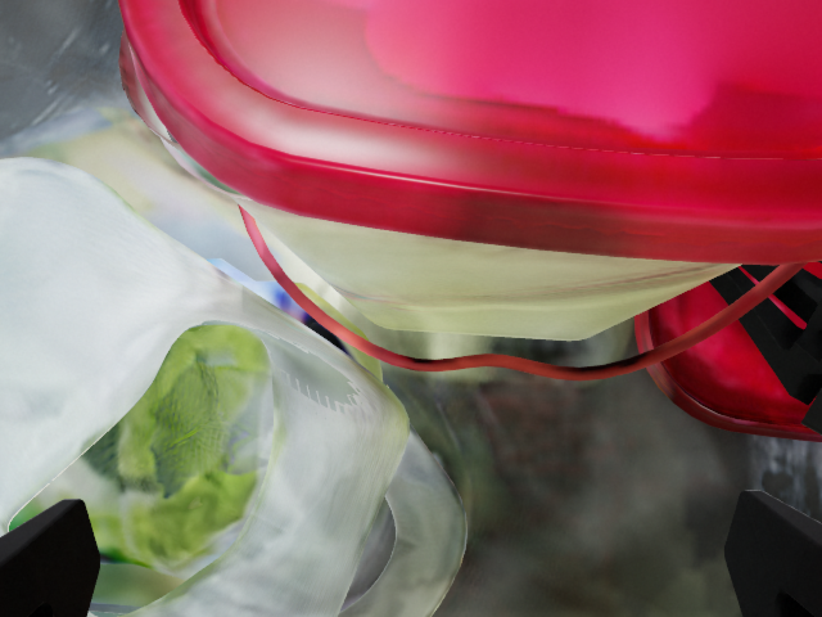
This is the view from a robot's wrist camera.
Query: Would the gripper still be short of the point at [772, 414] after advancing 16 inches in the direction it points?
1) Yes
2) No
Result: 2)
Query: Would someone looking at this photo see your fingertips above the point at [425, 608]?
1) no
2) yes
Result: 2)
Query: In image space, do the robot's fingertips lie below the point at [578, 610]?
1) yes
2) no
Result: 2)
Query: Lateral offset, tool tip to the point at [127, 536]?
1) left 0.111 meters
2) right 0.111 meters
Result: 1)
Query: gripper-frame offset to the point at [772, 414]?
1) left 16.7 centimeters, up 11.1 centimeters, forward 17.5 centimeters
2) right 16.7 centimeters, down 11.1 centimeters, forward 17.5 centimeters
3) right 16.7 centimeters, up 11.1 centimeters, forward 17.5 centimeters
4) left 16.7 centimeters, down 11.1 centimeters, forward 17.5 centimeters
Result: 2)
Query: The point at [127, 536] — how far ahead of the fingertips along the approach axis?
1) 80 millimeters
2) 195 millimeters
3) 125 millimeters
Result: 3)
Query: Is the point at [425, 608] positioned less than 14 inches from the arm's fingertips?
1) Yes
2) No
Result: 1)
